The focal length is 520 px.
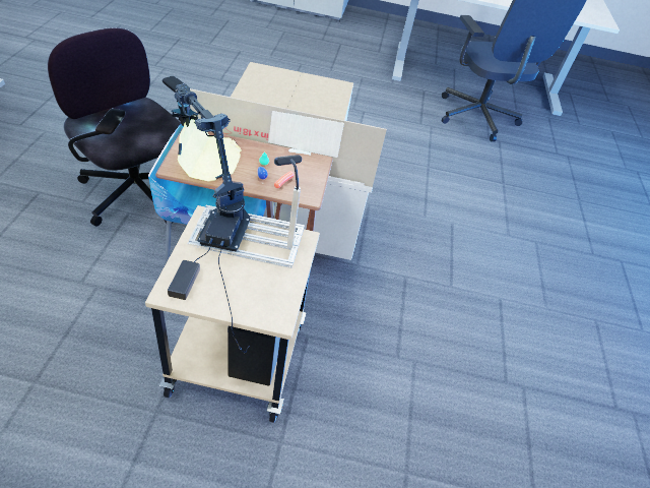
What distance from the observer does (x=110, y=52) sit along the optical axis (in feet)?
8.113

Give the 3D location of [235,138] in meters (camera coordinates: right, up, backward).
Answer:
(-0.389, 0.455, -2.233)

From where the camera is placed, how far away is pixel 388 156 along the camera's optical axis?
134.40 inches

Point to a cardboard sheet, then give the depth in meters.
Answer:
(355, 163), 2.248 meters

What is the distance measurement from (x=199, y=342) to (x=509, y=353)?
1.429m

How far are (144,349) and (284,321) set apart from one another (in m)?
0.864

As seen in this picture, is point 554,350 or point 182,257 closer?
point 182,257

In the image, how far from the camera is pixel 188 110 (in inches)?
77.03

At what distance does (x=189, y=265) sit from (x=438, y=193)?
6.309 feet

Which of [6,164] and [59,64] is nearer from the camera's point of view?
[59,64]

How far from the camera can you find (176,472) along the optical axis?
1.879m

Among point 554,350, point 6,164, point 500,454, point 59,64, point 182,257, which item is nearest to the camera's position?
point 182,257

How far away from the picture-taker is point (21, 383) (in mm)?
2029

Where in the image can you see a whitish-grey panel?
[299, 135]

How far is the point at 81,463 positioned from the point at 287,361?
2.700ft

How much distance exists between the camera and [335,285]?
258.9 cm

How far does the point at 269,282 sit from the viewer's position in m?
1.763

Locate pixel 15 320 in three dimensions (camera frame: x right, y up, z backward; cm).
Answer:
(-132.7, -32.9, -221.5)

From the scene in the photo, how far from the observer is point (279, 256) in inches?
72.82
